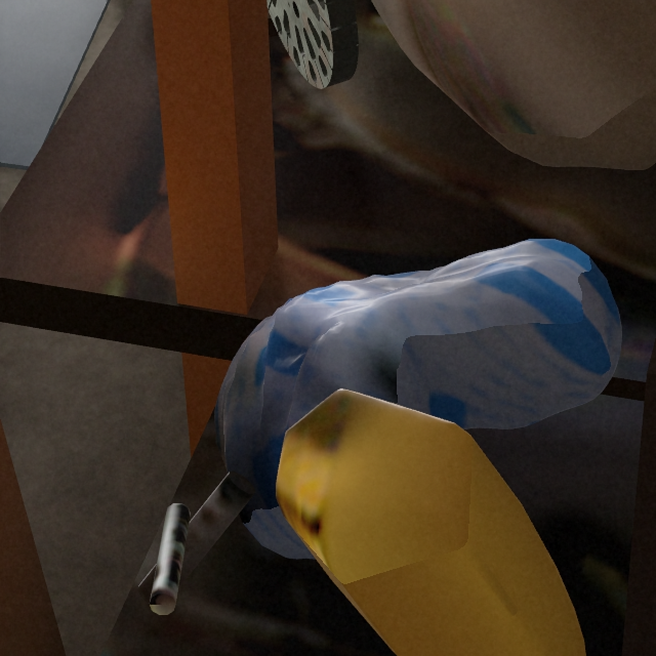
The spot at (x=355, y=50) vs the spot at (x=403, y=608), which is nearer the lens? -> The spot at (x=403, y=608).
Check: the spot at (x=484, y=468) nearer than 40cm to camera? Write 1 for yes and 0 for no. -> 0
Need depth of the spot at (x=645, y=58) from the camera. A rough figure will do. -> 100cm.
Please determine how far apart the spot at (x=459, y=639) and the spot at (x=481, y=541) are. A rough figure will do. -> 4cm.
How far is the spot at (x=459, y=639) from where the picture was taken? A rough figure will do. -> 78cm.
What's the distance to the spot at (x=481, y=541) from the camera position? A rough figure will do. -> 79cm.
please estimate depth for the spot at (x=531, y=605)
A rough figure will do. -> 79cm.
